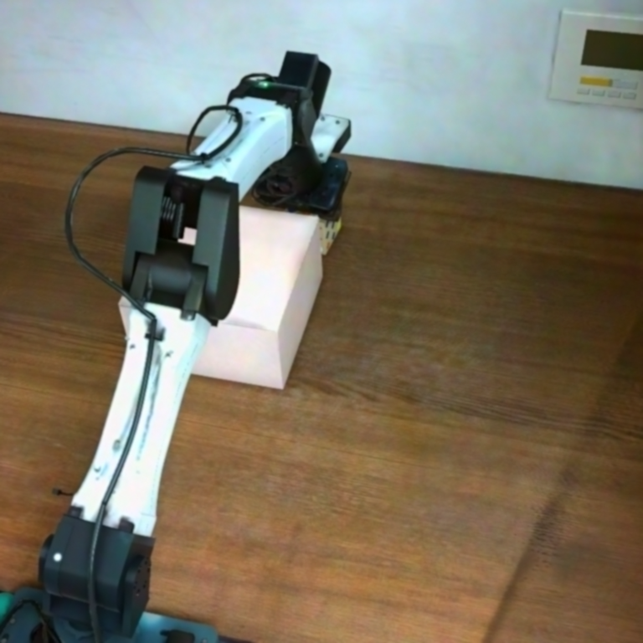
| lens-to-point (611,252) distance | 1309 millimeters |
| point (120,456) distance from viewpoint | 869 millimeters |
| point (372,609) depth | 1007 millimeters |
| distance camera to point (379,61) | 1329 millimeters |
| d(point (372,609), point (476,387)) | 294 millimeters |
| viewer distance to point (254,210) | 1234 millimeters |
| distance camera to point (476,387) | 1178 millimeters |
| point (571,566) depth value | 1029 millimeters |
